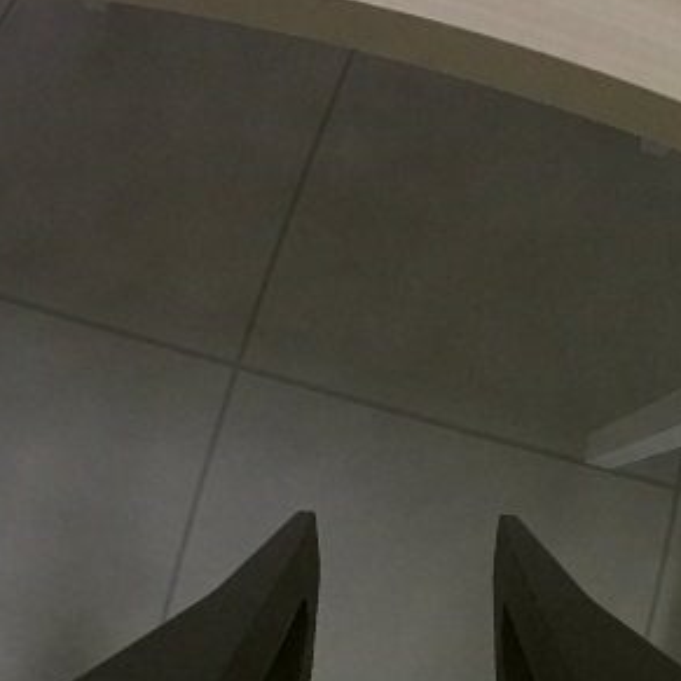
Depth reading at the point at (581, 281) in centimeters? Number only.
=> 97.7
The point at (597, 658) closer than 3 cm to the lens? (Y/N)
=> N
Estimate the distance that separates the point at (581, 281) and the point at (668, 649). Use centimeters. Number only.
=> 51.1
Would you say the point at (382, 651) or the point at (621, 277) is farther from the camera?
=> point at (621, 277)
